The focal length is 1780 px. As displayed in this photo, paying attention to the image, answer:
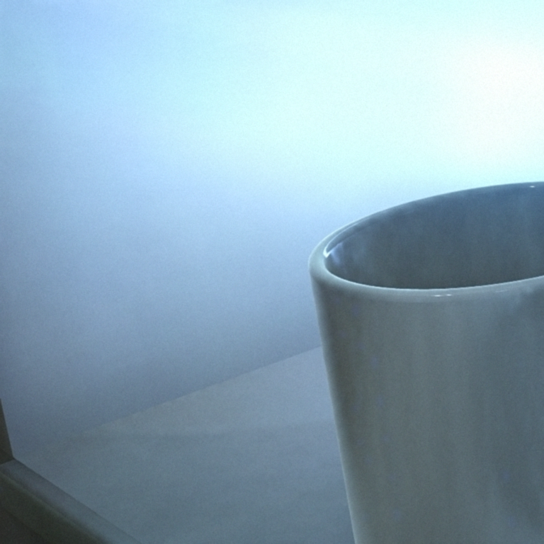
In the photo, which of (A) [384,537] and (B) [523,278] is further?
(B) [523,278]

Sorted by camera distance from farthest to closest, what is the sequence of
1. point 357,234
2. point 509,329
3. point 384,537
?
1. point 357,234
2. point 384,537
3. point 509,329

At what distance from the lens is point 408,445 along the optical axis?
0.418 metres

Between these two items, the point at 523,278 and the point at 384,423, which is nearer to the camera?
the point at 384,423

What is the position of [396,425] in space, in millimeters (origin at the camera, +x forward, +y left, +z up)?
(419, -29, -36)

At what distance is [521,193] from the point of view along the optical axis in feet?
1.568

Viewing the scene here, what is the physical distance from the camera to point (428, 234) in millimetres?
481

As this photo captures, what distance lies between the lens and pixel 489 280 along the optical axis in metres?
0.487

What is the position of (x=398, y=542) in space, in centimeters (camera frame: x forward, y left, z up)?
(43.2, -3.1, -6.6)

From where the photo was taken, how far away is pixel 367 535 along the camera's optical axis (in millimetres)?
443

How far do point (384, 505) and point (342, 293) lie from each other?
54mm

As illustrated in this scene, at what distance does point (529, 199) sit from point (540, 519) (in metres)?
0.101

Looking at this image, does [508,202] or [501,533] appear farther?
[508,202]

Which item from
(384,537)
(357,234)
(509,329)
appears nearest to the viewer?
(509,329)

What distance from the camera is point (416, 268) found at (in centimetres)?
48.2

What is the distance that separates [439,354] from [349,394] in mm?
33

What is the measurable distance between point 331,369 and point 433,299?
4.5 cm

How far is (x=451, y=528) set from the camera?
0.420m

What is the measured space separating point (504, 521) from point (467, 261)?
0.308 feet

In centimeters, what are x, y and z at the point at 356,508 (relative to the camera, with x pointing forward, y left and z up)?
(44.7, -2.1, -5.9)

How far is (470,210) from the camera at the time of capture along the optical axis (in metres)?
0.482

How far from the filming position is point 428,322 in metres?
0.404
